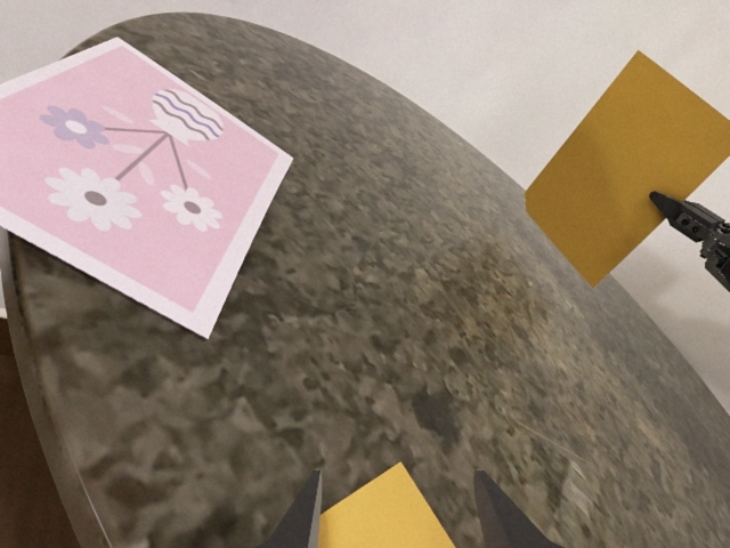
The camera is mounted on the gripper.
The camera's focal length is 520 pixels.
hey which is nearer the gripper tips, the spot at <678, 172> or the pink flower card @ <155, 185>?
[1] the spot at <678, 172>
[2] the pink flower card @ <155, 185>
2

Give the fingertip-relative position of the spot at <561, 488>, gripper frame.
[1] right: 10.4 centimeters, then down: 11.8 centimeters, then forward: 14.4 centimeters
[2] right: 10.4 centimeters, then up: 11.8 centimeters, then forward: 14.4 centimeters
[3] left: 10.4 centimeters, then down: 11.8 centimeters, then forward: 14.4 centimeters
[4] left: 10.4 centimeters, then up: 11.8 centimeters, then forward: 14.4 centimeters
1

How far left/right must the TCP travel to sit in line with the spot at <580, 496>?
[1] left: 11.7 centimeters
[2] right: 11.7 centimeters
2

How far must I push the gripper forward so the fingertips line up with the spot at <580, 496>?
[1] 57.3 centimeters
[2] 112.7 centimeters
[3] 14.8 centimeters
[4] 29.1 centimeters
3

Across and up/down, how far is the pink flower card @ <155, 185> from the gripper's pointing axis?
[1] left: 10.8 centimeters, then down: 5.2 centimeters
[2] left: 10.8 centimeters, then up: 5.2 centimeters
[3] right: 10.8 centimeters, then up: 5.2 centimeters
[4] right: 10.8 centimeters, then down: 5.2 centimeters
2

